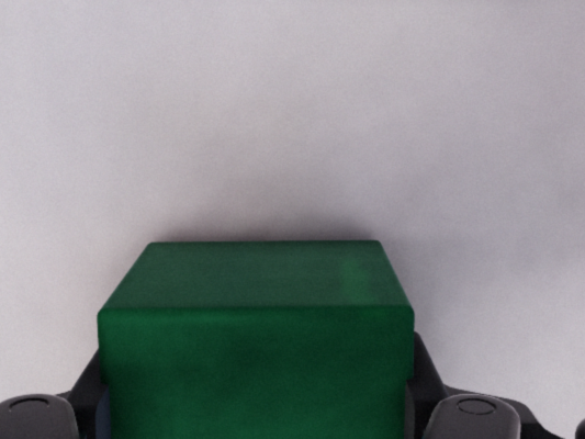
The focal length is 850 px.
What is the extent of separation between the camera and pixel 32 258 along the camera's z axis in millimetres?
182

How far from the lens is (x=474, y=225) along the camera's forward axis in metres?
0.181

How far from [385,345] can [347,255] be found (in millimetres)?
36

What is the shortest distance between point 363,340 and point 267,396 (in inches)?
0.70

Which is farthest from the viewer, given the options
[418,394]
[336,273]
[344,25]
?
[344,25]

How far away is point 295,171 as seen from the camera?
0.178m

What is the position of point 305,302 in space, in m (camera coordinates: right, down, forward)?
(0.002, 0.013, 0.135)

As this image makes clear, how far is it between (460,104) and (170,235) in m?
0.067

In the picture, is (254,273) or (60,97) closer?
(254,273)

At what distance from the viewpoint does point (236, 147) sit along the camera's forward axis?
17.7 cm

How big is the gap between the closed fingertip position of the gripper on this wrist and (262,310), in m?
0.037

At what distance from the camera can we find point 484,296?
0.184m

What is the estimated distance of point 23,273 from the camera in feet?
0.598

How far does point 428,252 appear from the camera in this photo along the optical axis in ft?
0.596

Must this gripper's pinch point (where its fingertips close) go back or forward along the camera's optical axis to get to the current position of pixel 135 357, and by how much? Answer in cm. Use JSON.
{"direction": "back", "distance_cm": 3.3}

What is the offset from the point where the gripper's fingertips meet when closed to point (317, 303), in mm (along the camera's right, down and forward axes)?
(10, -17, -32)

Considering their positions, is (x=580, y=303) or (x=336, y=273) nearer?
(x=336, y=273)

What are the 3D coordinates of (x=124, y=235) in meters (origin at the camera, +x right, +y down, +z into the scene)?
(-0.036, 0.003, 0.181)

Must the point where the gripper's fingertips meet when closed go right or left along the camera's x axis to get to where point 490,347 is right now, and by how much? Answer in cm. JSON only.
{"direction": "right", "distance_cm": 4.9}

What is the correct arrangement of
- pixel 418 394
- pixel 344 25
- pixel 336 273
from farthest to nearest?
1. pixel 344 25
2. pixel 336 273
3. pixel 418 394

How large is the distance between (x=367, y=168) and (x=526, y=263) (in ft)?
0.132

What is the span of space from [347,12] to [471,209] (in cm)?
4.9

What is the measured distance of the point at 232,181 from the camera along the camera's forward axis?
0.178 metres

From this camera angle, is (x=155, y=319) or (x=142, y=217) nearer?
(x=155, y=319)

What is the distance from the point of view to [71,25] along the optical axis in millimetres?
172

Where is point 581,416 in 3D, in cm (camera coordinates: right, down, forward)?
(6.4, 4.4, 18.9)

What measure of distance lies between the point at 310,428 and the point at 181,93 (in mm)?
76
